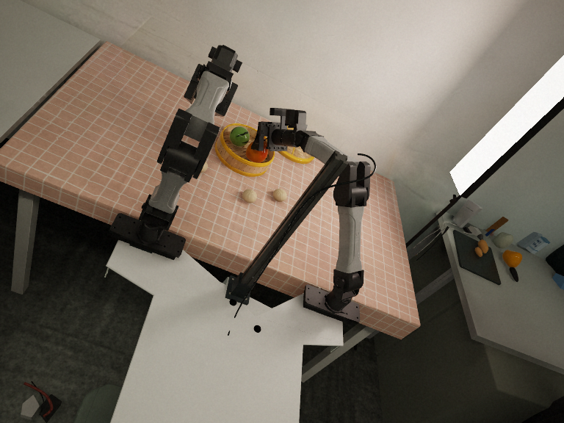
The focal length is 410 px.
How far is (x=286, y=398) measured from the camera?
1.072m

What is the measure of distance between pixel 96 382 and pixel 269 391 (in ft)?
2.773

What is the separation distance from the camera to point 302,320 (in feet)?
4.122

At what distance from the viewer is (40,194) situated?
3.792 feet

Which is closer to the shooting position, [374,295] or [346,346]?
[374,295]

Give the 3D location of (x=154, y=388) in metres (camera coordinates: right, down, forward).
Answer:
(-0.289, 0.402, 0.938)

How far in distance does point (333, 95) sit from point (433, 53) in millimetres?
416

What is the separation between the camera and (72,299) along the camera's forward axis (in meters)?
1.704

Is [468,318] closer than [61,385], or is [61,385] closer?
[61,385]

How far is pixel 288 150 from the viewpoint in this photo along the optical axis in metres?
1.737

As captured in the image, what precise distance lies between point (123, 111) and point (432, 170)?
1.389 m

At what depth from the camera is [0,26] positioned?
143.9cm

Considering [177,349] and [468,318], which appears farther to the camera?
[468,318]

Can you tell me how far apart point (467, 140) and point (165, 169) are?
4.835 feet

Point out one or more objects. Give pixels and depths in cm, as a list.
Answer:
- green toy watermelon (236, 134): 152.2 cm
- dark rectangular slab (487, 265): 196.7 cm

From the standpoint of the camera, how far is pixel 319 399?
1.946 meters

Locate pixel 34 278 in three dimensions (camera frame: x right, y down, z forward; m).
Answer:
(-1.009, 0.274, 1.687)

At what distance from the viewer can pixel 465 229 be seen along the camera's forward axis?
82.63 inches
